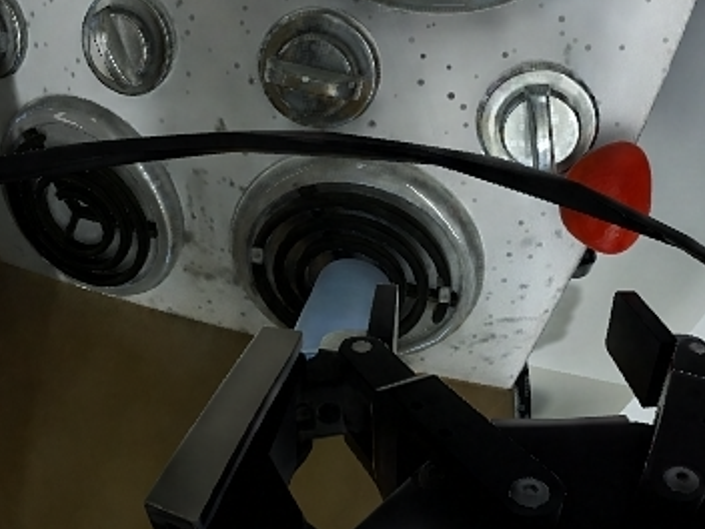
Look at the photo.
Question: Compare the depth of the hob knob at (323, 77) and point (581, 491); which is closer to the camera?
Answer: point (581, 491)

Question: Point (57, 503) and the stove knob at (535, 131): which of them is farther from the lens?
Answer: point (57, 503)

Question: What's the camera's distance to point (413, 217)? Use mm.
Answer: 235 mm

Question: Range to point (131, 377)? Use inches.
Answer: 11.5 in

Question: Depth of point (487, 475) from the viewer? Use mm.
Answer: 72 mm

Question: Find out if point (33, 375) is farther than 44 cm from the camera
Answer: no

